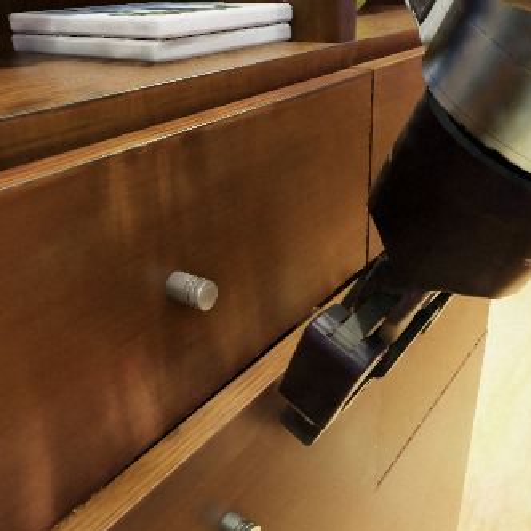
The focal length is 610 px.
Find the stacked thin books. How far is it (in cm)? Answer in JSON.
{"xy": [104, 21], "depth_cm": 28.1}
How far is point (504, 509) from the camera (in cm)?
144.2
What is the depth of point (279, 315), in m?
0.317
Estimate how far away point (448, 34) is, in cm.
19.2
